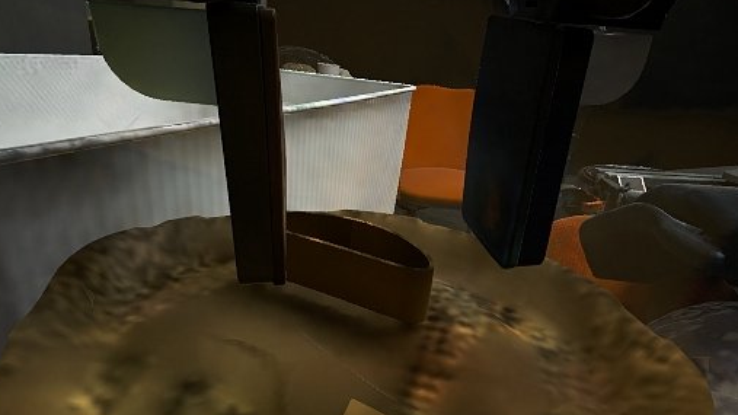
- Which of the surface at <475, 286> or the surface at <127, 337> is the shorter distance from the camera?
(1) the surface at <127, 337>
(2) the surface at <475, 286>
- 1
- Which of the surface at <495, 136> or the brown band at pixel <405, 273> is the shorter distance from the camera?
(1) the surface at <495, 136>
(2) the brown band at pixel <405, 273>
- 1
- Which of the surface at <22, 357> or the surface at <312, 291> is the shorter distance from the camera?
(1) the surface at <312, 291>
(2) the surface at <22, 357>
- 2
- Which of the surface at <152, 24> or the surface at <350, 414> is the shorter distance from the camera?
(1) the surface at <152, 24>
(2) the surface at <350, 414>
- 1
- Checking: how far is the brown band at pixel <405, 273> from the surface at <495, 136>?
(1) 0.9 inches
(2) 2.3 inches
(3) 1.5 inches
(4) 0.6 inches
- 3
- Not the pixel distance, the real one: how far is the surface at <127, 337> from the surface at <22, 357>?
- 0.8 inches
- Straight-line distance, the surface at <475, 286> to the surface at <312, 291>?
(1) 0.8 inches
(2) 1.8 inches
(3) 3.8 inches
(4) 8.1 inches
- 2
